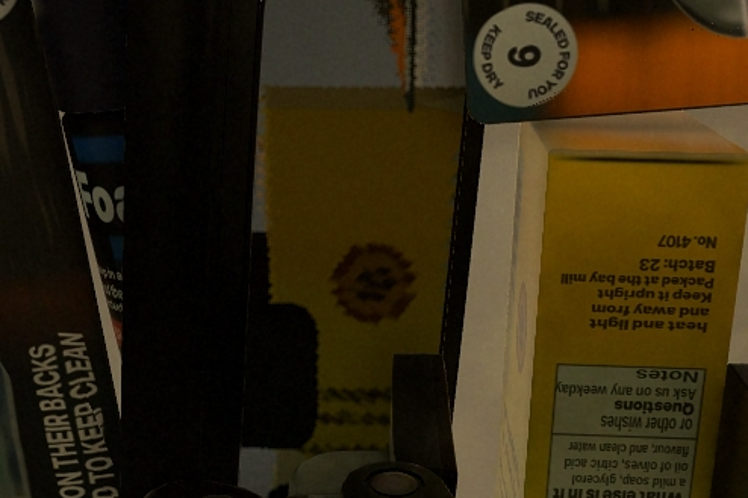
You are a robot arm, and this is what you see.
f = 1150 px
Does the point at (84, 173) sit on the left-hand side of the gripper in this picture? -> yes
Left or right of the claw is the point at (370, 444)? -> left
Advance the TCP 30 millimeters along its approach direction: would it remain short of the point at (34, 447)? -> no
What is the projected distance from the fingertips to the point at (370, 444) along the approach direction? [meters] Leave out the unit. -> 0.008
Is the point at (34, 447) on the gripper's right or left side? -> left
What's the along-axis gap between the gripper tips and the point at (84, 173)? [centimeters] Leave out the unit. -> 0.9
